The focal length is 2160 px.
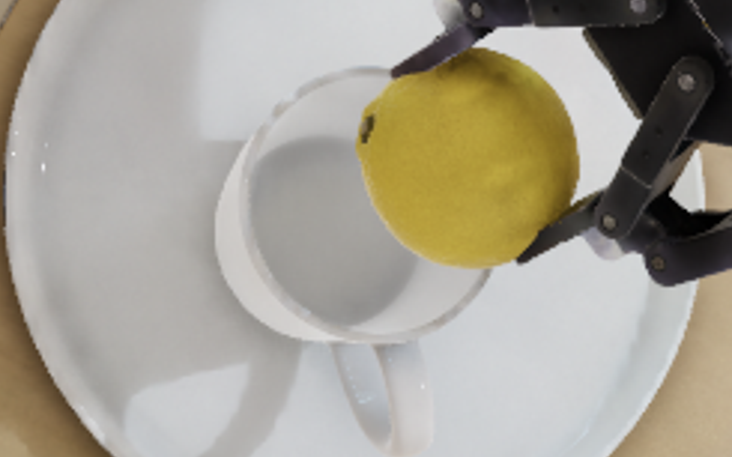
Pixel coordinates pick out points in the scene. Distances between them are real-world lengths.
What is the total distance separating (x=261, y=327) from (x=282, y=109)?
4.69 inches

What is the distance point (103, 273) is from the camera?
0.792 m

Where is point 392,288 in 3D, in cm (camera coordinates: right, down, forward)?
(1.0, 2.2, 80.4)

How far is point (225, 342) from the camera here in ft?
2.622

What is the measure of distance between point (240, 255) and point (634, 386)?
0.182 meters

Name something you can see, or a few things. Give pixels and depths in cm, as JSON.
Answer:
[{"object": "yellow lemon", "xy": [500, 183], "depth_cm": 63.9}]

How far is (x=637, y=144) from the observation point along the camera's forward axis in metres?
0.612

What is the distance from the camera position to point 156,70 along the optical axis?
0.806 metres

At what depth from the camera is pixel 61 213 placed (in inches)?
31.17

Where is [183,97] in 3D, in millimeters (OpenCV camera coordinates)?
(-68, -49, 807)

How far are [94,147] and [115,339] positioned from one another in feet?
0.231

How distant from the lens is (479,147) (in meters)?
0.638

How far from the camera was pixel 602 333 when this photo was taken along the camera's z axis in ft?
2.728

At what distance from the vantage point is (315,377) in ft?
2.640

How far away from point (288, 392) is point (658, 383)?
0.462 ft
